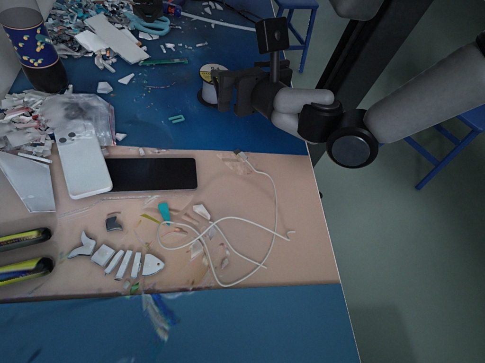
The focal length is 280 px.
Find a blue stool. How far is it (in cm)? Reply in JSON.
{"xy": [474, 121], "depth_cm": 132.8}
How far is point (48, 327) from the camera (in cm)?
34.2
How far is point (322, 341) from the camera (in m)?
0.395
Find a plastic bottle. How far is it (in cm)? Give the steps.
Pixel: (42, 66)
Opposite edges: (16, 52), (50, 37)
Span in the image = sqrt((50 - 16)^2 + (52 - 37)^2) = 37 px
Physical span ≈ 6.0 cm
Depth = focal length * physical span / span in the image = 280 * 6.0 / 37 = 45.4 cm
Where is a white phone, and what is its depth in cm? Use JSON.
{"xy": [85, 161], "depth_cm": 45.4}
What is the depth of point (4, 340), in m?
0.328
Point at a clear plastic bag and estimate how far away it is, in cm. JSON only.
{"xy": [56, 113], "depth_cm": 49.1}
